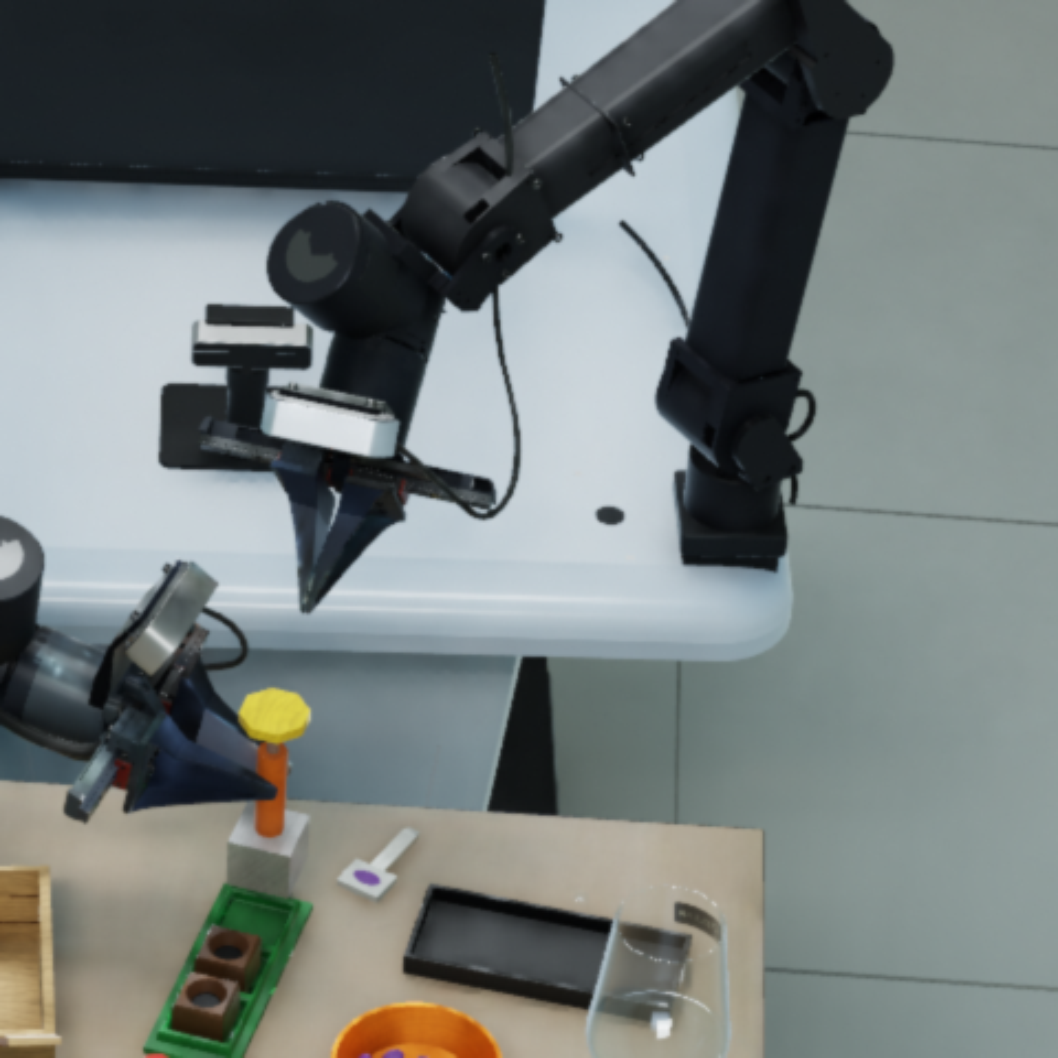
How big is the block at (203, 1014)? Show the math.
Actual size ≈ 3.7 cm
Opposite edges: (198, 1037), (213, 976)
Apparent size = √((213 - 198)² + (1037 - 976)²) = 63 px
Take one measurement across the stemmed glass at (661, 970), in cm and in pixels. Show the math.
Actual size ≈ 6.7 cm
Opposite edges: (599, 970), (726, 970)
Apparent size = 726 - 599 = 127 px
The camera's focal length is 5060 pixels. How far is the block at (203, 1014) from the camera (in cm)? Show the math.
Distance = focal length · actual size / apparent size = 5060 · 3.7 / 63 = 297.2 cm
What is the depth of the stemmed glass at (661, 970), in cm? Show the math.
Distance = focal length · actual size / apparent size = 5060 · 6.7 / 127 = 266.9 cm
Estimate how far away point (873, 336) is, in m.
4.697
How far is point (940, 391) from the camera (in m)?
4.638
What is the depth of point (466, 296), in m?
2.898
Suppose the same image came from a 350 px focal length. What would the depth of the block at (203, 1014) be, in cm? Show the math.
Distance = focal length · actual size / apparent size = 350 · 3.7 / 63 = 20.6 cm
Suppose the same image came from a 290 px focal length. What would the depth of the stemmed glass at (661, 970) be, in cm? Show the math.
Distance = focal length · actual size / apparent size = 290 · 6.7 / 127 = 15.3 cm
